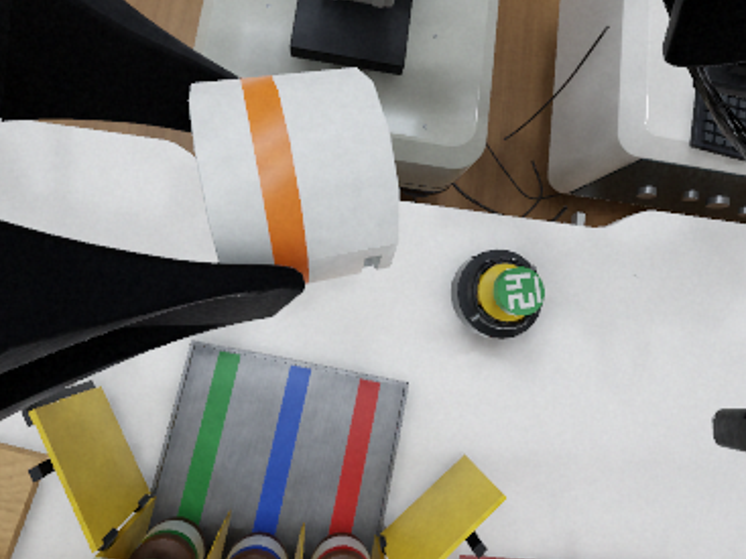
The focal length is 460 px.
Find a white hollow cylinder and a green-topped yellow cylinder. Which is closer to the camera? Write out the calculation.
White hollow cylinder: pixel (305, 135), depth ≈ 11.5 cm
Green-topped yellow cylinder: pixel (501, 291), depth ≈ 31.1 cm
Compare the depths: 11.5 < 31.1
Closer to the camera: white hollow cylinder
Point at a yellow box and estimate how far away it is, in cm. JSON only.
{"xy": [269, 425], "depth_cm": 33.5}
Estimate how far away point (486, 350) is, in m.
0.367
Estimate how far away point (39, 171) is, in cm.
35.1
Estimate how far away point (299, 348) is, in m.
0.352
